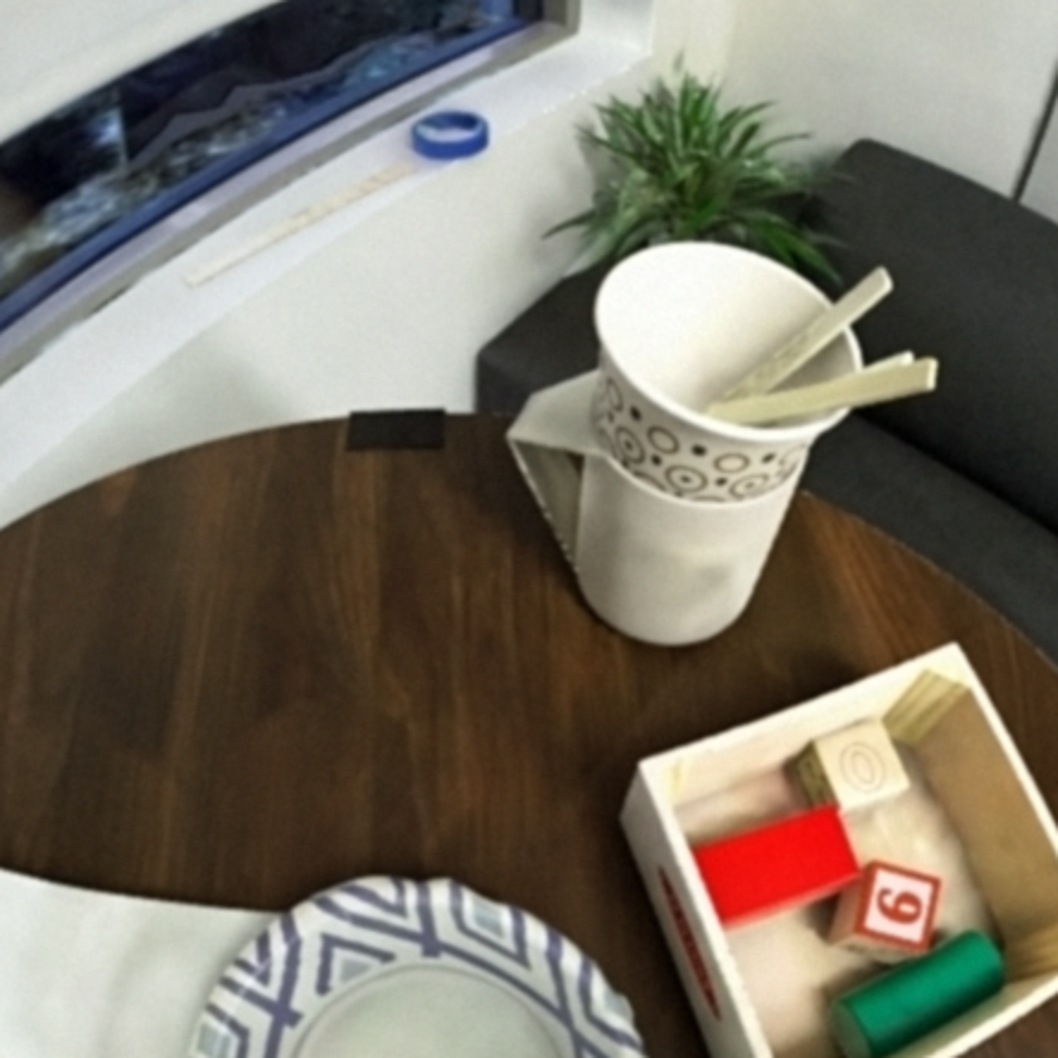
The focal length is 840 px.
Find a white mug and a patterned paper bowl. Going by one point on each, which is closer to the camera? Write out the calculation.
White mug: at (646, 531), depth ≈ 29.0 cm
Patterned paper bowl: at (342, 1042), depth ≈ 26.1 cm
Depths: 26.1 < 29.0
Closer: patterned paper bowl
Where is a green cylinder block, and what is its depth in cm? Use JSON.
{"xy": [939, 977], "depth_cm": 23.8}
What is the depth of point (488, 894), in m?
0.295
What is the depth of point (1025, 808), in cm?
24.8
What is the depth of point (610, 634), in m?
0.359
